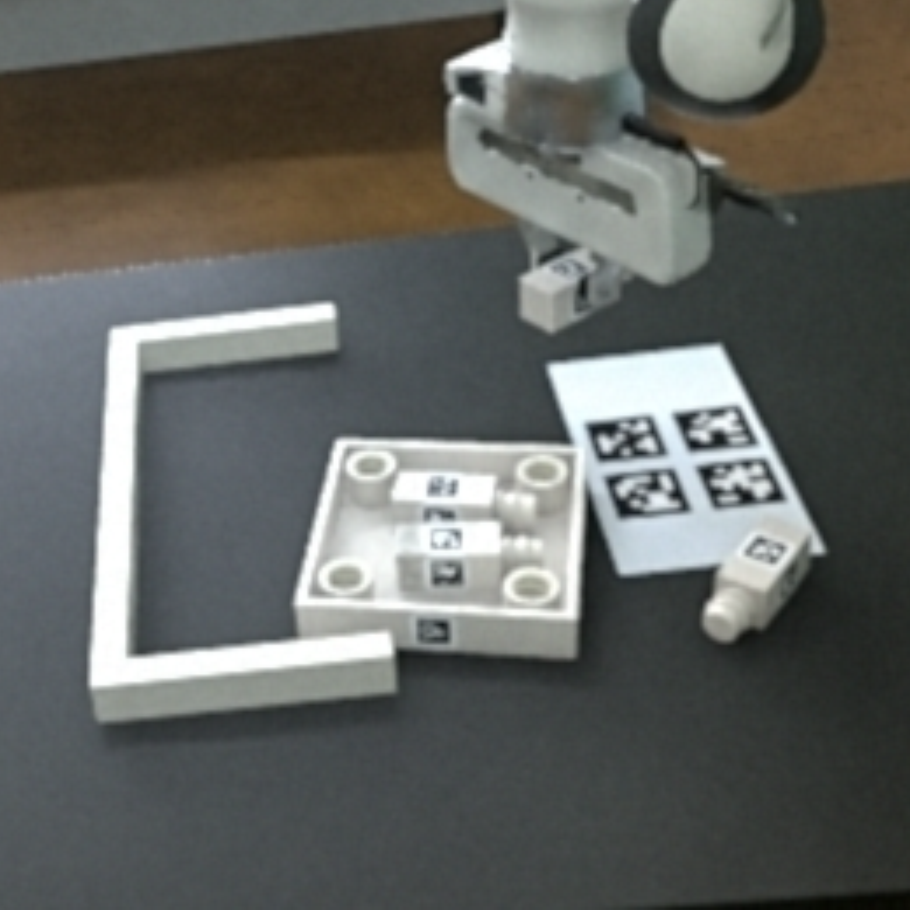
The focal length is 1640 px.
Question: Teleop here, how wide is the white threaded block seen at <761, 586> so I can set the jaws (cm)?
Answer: Around 4.0 cm.

